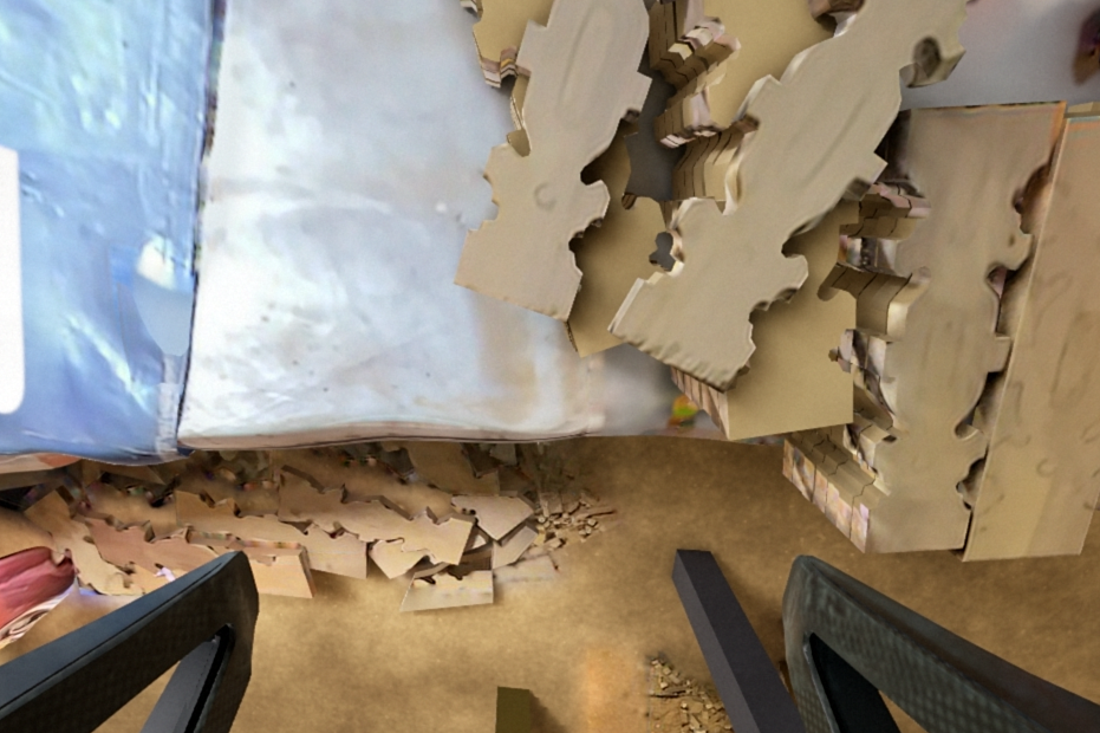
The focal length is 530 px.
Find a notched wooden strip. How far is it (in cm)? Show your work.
Position in the image: (924, 377)
Edge pixels: (876, 553), (980, 105)
Size in the image = √((980 − 876)² + (553 − 105)²) = 460 px
Real size ≈ 23.1 cm
Depth = focal length × real size ÷ size in the image = 530 × 23.1 ÷ 460 = 26.6 cm
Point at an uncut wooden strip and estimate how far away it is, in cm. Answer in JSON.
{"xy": [1037, 420], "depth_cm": 27.8}
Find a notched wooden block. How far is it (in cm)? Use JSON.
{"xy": [765, 4], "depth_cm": 21.9}
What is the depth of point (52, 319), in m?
0.352
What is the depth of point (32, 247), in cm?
33.7
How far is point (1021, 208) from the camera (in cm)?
25.7
